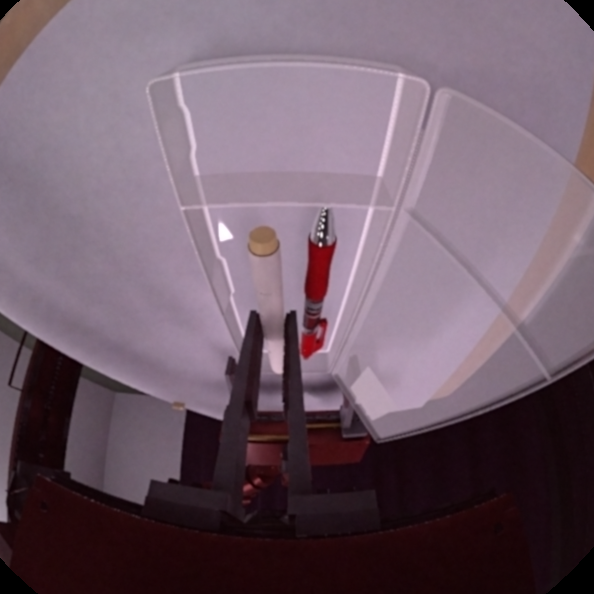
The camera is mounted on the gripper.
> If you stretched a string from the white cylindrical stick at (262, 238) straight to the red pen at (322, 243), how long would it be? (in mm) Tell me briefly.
Roughly 25 mm.
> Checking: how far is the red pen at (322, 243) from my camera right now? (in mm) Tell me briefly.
About 102 mm.
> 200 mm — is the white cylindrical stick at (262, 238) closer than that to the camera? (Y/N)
Y
